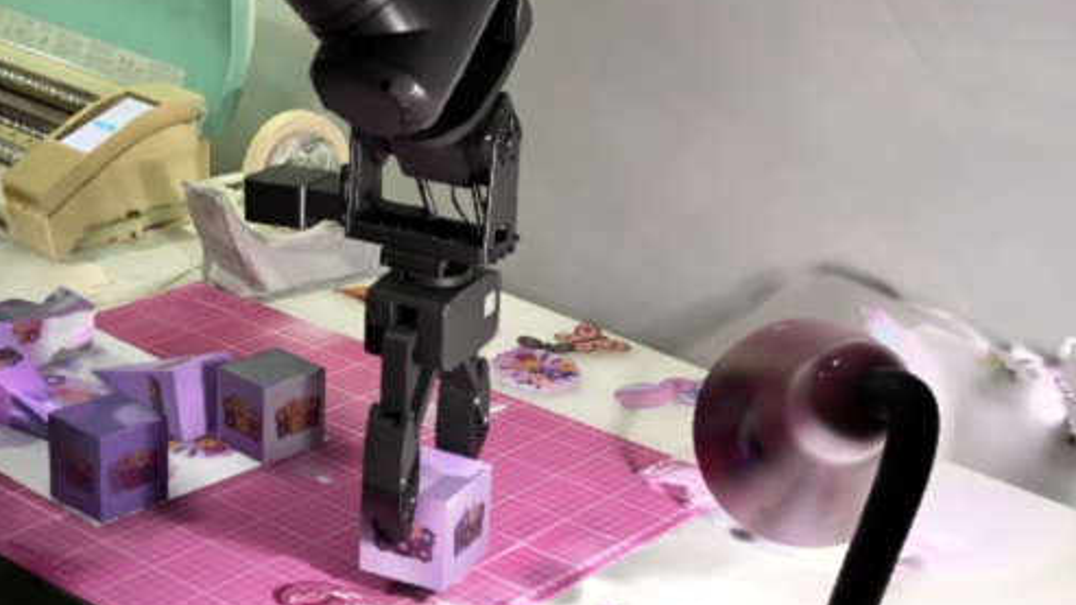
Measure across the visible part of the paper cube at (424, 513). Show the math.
Physical span ≈ 9.3 cm
Edges: (420, 585), (428, 448)
Apparent span = √((428 - 420)² + (585 - 448)²) = 137 px
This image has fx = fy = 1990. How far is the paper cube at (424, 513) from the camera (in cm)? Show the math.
Distance from the camera = focal length · physical span / apparent span = 1990 · 9.3 / 137 = 135.1 cm
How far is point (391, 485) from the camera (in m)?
1.211
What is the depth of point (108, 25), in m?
2.071
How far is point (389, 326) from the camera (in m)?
1.197
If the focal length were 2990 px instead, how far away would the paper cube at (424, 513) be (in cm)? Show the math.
Distance from the camera = focal length · physical span / apparent span = 2990 · 9.3 / 137 = 203.0 cm
